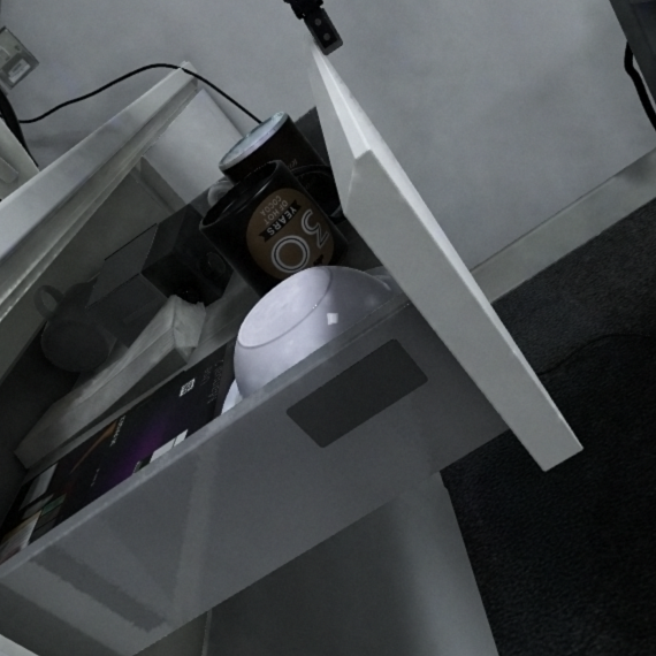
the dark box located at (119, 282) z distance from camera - 64.9cm
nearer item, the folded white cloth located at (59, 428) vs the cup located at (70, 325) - the folded white cloth
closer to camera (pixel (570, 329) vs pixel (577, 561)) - pixel (577, 561)
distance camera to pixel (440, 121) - 135.0cm
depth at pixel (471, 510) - 115.3cm
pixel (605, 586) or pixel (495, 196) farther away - pixel (495, 196)
